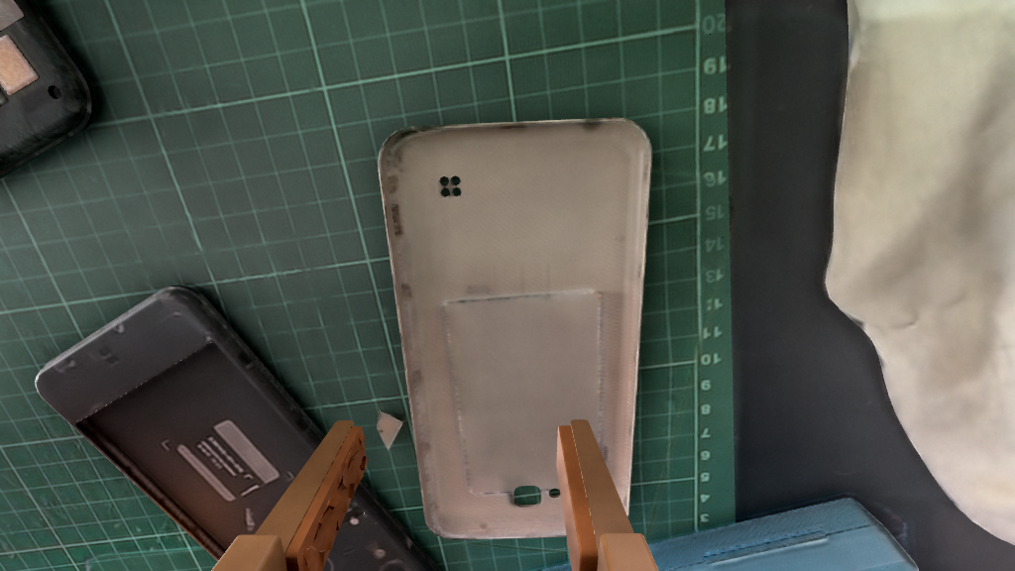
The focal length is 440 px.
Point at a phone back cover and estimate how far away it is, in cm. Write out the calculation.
Pixel: (490, 338)
Edges: (400, 335), (641, 325)
Size in the image = sqrt((641 - 400)**2 + (335 - 325)**2) = 241 px
Actual size ~ 7.7 cm
Distance from the camera = focal length * actual size / size in the image = 440 * 7.7 / 241 = 14.1 cm
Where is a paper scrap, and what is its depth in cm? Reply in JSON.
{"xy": [386, 424], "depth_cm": 15.5}
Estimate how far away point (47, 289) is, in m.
0.14
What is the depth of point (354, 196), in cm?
13.2
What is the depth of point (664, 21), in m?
0.12
